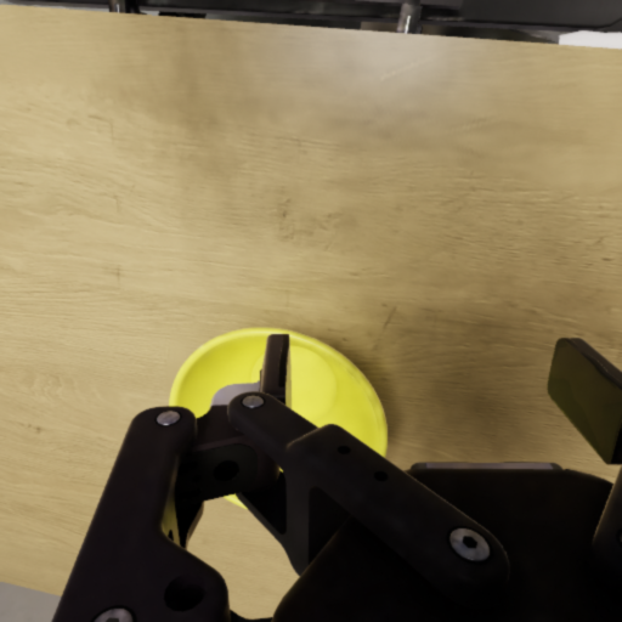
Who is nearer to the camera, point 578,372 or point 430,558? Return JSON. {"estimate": "point 430,558"}
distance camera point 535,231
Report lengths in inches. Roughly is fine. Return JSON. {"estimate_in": 14}
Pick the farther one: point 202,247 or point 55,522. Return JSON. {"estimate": "point 55,522"}
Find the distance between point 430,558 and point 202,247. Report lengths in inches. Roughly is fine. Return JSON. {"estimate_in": 14}
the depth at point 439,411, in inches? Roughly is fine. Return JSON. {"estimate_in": 17}
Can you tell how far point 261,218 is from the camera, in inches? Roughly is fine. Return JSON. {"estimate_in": 15}
